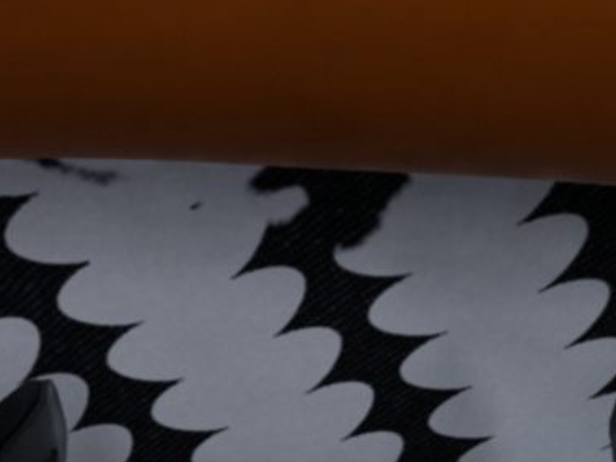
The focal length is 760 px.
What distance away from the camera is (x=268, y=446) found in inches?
8.51

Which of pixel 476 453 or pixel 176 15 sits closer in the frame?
pixel 176 15

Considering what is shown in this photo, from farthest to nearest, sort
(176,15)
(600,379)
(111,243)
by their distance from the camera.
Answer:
(600,379), (111,243), (176,15)

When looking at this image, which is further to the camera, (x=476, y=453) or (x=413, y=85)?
(x=476, y=453)

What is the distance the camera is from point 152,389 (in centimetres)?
20.4

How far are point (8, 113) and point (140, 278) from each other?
0.104 m

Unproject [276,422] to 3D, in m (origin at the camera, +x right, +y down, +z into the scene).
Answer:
(-0.009, 0.054, 0.212)

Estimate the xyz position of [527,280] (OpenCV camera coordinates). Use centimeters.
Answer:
(5.6, 1.3, 19.2)

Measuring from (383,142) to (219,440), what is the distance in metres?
0.147

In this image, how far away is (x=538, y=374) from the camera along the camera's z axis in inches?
8.15

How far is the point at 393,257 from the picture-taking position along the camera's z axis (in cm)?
18.8

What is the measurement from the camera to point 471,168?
10.1 centimetres

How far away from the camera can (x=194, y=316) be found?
0.193 m

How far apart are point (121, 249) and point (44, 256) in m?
0.019

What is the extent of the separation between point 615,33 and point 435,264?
12.0 cm

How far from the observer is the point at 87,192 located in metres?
0.175

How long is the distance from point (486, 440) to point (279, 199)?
0.322 feet

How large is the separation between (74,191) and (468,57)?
0.122 metres

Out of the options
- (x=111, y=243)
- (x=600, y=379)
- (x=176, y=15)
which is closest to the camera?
(x=176, y=15)

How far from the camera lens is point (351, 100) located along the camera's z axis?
0.264ft

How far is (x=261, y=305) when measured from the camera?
193mm

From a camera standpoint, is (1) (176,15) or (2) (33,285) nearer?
(1) (176,15)

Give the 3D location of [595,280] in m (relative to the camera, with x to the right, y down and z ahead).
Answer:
(0.073, 0.013, 0.193)
